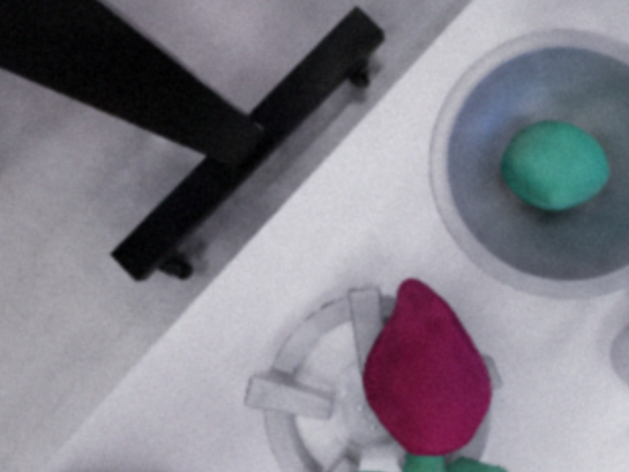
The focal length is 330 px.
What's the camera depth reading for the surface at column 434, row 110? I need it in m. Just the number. 0.192
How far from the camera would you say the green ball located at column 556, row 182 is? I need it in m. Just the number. 0.174
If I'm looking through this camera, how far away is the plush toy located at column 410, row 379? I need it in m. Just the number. 0.134
